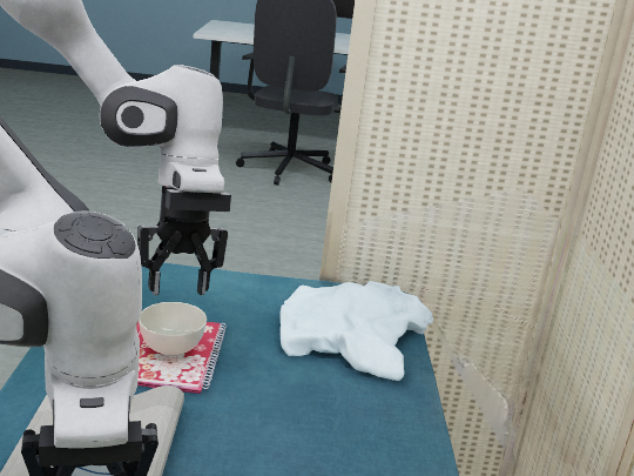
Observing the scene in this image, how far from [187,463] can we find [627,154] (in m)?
0.929

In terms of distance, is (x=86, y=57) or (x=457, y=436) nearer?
(x=86, y=57)

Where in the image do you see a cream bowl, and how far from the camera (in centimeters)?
[167,329], 135.1 centimeters

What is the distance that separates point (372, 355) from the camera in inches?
52.84

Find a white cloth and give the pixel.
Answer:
(337,326)

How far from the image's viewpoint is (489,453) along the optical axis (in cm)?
187.0

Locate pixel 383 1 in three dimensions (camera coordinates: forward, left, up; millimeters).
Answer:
(1454, -128, 459)

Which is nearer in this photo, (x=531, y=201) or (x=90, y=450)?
(x=90, y=450)

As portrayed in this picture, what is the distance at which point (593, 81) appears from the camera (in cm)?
152.5

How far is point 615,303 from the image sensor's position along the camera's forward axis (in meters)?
1.362

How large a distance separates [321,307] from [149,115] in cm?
59.3

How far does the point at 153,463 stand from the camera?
3.317 ft

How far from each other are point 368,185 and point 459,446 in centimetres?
70.0

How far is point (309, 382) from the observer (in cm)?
130.2

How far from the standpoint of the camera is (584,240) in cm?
155.9

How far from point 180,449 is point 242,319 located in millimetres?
401

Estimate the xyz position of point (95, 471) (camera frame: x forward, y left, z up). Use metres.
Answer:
(0.815, 0.239, -0.252)

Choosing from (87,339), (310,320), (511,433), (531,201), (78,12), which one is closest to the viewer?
(87,339)

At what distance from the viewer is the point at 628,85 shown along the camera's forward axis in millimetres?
1420
